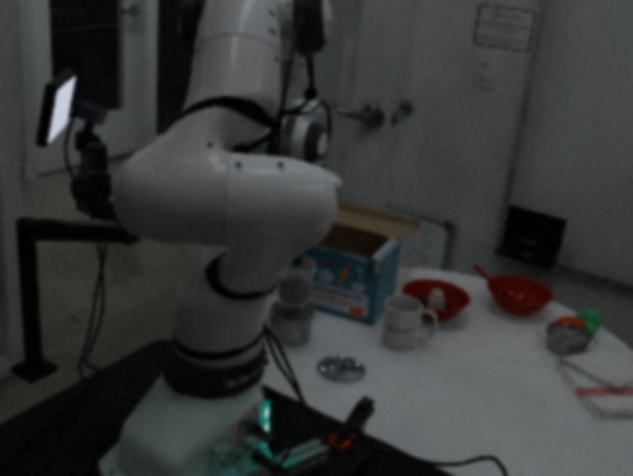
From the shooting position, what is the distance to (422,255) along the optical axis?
279.2 centimetres

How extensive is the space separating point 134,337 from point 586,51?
1972 mm

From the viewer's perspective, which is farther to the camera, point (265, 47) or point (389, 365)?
point (389, 365)

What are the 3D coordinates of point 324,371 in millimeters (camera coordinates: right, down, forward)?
(16, 268, 1476)

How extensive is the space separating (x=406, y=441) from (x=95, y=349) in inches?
71.84

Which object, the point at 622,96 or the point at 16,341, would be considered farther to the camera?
the point at 16,341

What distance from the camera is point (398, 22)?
234.7cm

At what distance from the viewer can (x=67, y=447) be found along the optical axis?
995 millimetres

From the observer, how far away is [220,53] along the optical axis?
0.85 m

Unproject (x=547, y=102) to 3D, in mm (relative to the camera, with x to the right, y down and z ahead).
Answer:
(767, -449, 2387)

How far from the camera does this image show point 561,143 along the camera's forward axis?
2402 mm

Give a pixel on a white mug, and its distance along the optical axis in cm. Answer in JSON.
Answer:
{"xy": [394, 326], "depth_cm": 155.3}

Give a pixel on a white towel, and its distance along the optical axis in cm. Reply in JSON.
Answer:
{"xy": [616, 375], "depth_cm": 151.8}

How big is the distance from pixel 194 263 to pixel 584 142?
6.069 feet

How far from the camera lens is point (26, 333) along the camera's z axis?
111.2 centimetres

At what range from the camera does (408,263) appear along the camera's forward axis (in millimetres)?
2829

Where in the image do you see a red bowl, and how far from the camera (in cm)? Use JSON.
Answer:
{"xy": [526, 288], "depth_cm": 184.9}

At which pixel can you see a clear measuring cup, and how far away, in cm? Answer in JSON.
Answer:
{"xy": [296, 283], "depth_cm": 149.2}

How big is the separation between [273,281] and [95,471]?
34.8 cm

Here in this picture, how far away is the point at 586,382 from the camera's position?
1497 millimetres
